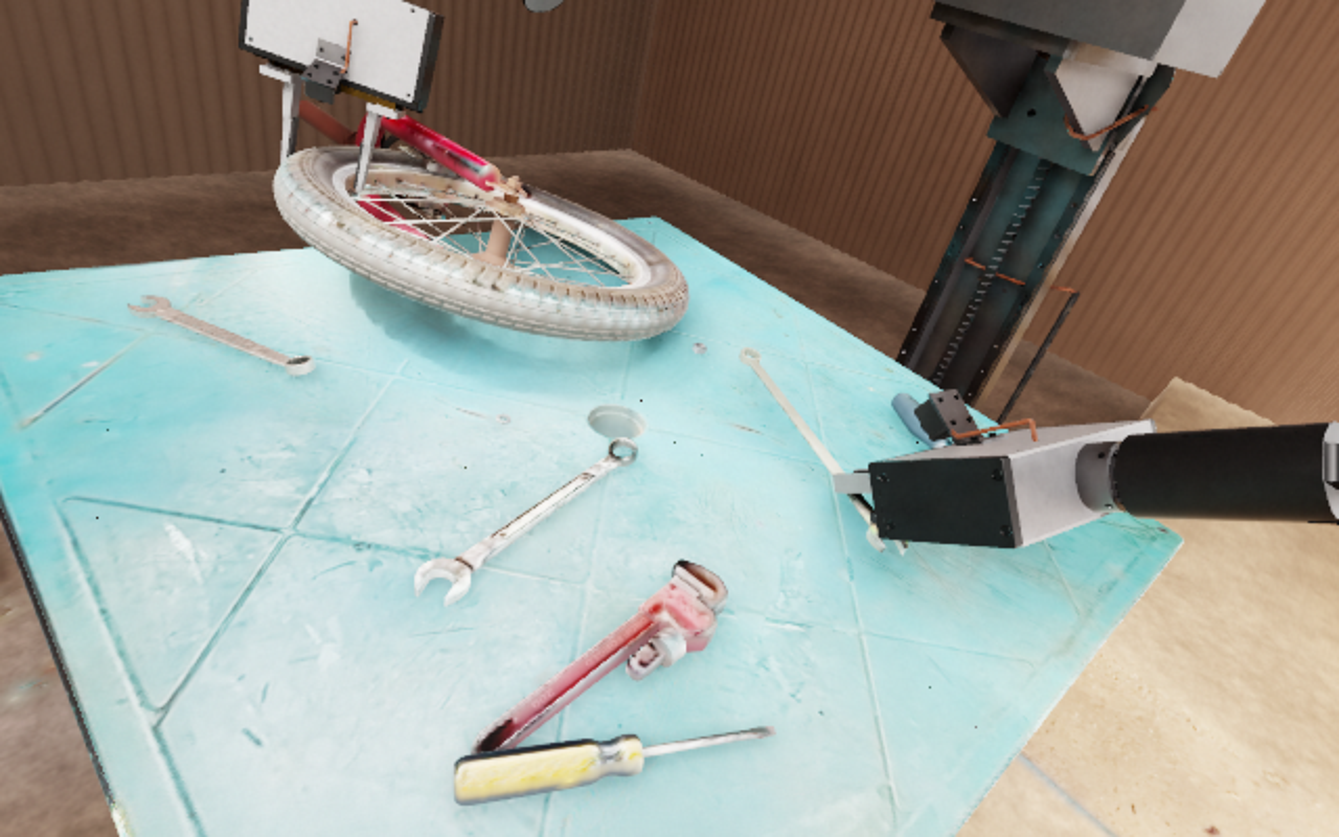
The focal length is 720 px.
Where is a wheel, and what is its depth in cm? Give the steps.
Position in the image: (609, 317)
Endpoints: (274, 190), (688, 303)
Span in pixels = √((688 − 274)² + (303 − 190)²) = 429 px
Actual span ≈ 36.7 cm
Distance = focal length × actual span ÷ span in pixels = 720 × 36.7 ÷ 429 = 61.6 cm
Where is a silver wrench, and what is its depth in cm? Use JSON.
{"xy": [802, 425], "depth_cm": 57.8}
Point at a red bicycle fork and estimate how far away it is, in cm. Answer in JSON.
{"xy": [415, 132], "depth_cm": 75.1}
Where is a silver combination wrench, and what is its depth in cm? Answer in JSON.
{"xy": [540, 511], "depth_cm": 49.7}
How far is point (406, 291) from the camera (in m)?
0.555
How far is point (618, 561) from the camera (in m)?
0.484
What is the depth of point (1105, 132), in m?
0.799
